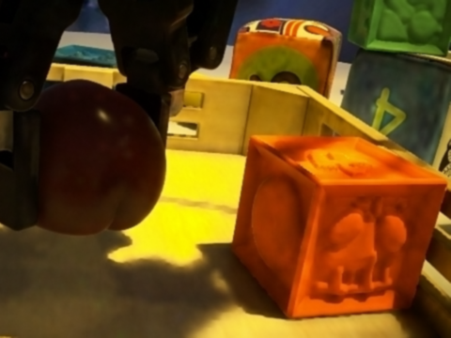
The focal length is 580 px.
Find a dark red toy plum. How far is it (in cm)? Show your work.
Position in the image: (87, 161)
Edges: (97, 82), (102, 231)
Size in the image = √((102 − 97)² + (231 − 82)²) = 149 px
Actual size ≈ 4.7 cm
Distance from the camera = focal length × actual size / size in the image = 580 × 4.7 / 149 = 18.3 cm
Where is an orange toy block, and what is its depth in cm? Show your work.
Position in the image: (341, 258)
Edges: (237, 213), (429, 245)
Size in the image = √((429 − 237)² + (245 − 213)²) = 195 px
Actual size ≈ 7.3 cm
Distance from the camera = focal length × actual size / size in the image = 580 × 7.3 / 195 = 21.7 cm
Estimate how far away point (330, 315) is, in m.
0.211
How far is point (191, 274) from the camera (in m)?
0.229
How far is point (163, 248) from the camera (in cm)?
24.8
